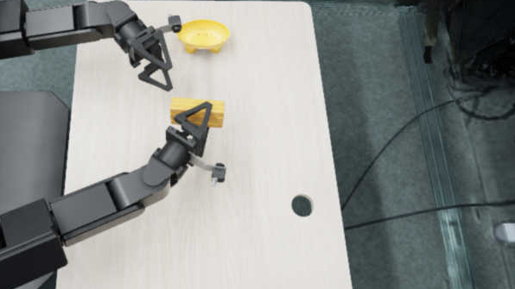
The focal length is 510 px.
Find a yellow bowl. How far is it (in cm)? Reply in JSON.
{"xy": [206, 36], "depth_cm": 125.7}
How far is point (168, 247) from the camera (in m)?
1.055
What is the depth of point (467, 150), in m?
1.896
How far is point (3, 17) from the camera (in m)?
1.041
